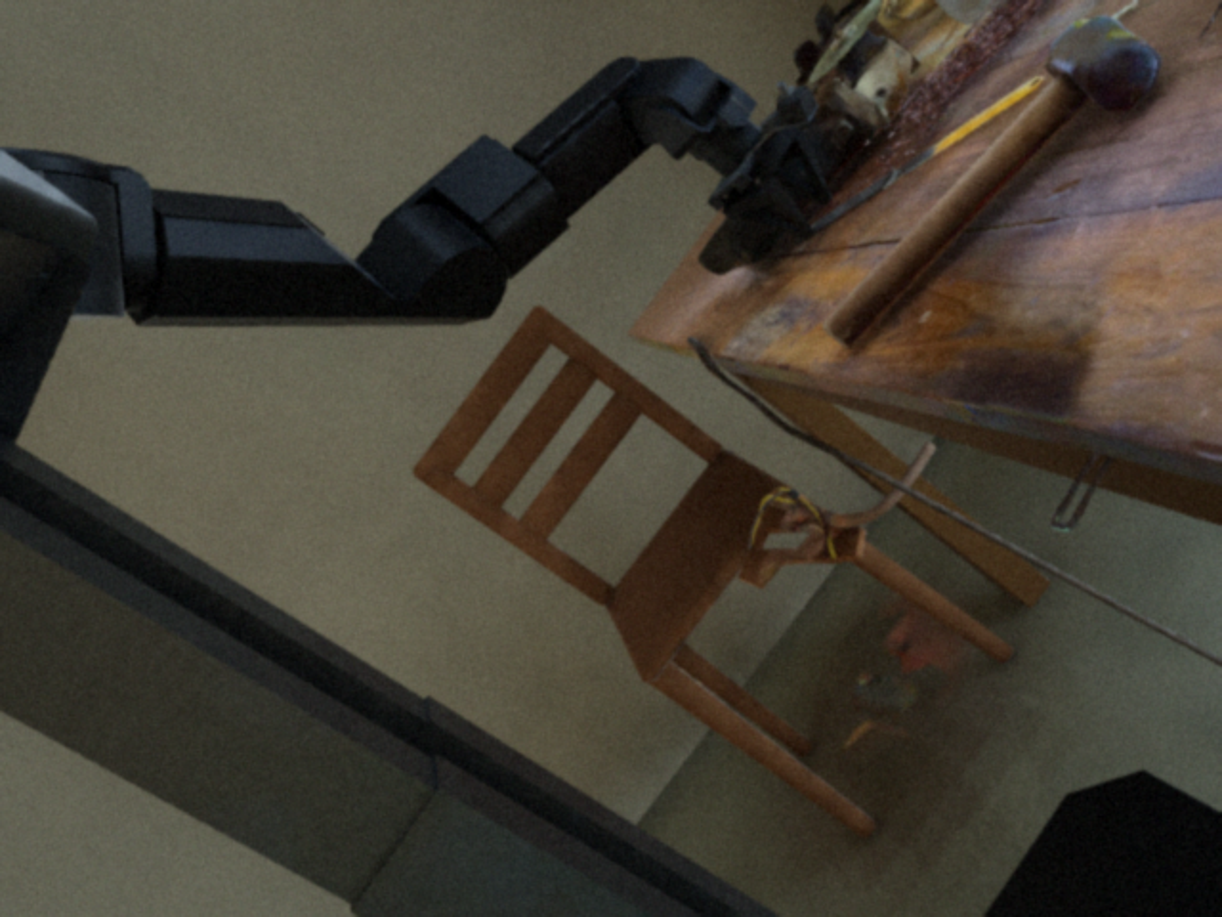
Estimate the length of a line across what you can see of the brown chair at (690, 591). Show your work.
True size ≈ 35.4 cm
Edge pixels: (635, 666), (775, 477)
Size in the image = √((775 − 635)² + (666 − 477)²) = 235 px
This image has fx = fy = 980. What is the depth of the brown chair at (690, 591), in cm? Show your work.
Distance = focal length × true size / size in the image = 980 × 35.4 / 235 = 147.6 cm
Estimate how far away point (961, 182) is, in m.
0.673
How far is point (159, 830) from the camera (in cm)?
204.6
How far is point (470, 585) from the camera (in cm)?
206.6
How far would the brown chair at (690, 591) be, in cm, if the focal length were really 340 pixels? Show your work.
Distance = focal length × true size / size in the image = 340 × 35.4 / 235 = 51.2 cm
